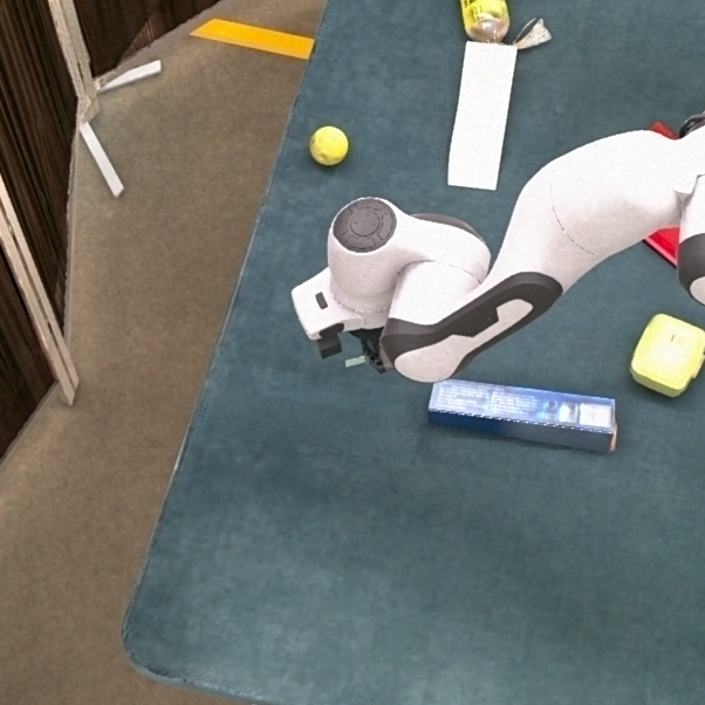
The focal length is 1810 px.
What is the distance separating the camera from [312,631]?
7.184 feet

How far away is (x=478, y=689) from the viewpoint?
7.054ft

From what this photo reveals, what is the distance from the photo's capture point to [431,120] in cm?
252.0

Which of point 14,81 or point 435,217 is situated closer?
point 435,217

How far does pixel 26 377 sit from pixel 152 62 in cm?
80.3

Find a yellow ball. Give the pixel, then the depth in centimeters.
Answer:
(335, 146), 245.3 centimeters

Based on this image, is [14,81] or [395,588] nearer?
[395,588]

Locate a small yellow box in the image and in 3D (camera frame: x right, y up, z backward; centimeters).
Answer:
[668, 370], at (39.8, -2.3, -228.1)

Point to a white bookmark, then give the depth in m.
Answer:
[470,166], 2.474 m

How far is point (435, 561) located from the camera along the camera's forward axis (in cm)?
222.5

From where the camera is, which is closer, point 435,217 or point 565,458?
point 435,217

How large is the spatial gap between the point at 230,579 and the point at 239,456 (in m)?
0.17

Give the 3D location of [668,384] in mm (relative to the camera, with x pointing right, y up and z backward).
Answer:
(397, -40, -2275)

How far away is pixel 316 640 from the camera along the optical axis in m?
2.19

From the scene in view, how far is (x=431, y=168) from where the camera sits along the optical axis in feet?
8.15

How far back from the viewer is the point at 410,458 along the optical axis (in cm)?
228.9

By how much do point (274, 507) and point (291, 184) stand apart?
47.7cm

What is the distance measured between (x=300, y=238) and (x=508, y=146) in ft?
1.04

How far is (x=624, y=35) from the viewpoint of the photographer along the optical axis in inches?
101.32

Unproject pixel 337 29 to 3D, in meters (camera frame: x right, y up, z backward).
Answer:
(-0.021, 0.463, -2.597)

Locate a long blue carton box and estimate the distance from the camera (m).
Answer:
(589, 424), 2.257 m
